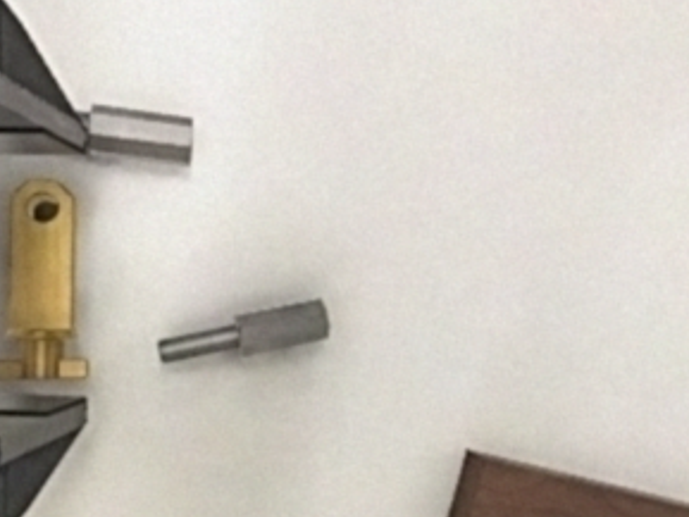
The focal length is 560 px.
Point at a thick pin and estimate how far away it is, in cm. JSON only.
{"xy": [113, 132], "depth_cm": 16.5}
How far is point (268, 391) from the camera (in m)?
0.197
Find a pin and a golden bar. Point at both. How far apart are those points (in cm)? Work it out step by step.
Pin: pixel (251, 325), depth ≈ 17.9 cm
Golden bar: pixel (32, 325), depth ≈ 16.3 cm
Offset across the image ≈ 6.3 cm
Depth offset = 17.9 - 16.3 = 1.6 cm
Distance = √(offset across the image² + depth offset²) = √(6.3² + 1.6²) = 6.5 cm
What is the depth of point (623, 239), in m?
0.229
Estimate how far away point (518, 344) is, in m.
0.220
